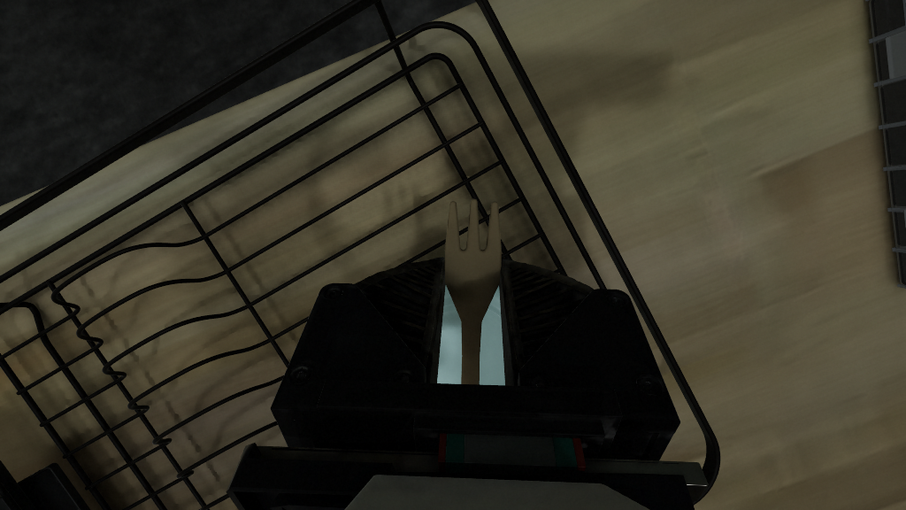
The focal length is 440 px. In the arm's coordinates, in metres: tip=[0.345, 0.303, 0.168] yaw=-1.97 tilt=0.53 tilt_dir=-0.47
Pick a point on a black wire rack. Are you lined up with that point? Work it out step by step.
Black wire rack: at (26, 207)
Going straight down, the gripper lands at: (466, 237)
Error right in the image ≈ -0.213 m
Error up in the image ≈ 0.019 m
Image right, in the arm's axes = (cos(yaw), sin(yaw)) = (cos(-1.97), sin(-1.97)) = (-0.389, -0.921)
Image up, in the arm's axes = (-sin(yaw), cos(yaw)) = (0.921, -0.389)
Move = error right × image right + error up × image up = -0.213 × (-0.389, -0.921) + 0.019 × (0.921, -0.389) = (0.100, 0.189) m
New position = tip + move = (0.345, 0.303) + (0.100, 0.189) = (0.445, 0.492) m
Length of the move = √(0.100² + 0.189²) = 0.214 m
Lined up (within 0.02 m)? 0.214 ≥ 0.02, so no
